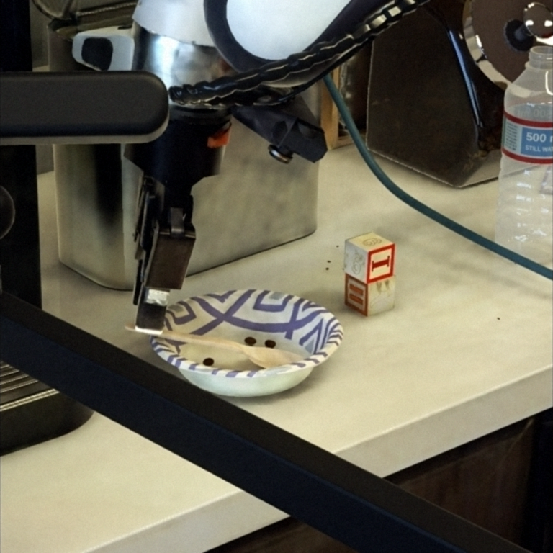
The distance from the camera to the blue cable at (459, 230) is 1.60 m.
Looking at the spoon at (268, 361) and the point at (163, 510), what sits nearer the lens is the point at (163, 510).
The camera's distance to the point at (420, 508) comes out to 0.69 m.
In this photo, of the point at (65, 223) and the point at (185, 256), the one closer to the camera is the point at (185, 256).
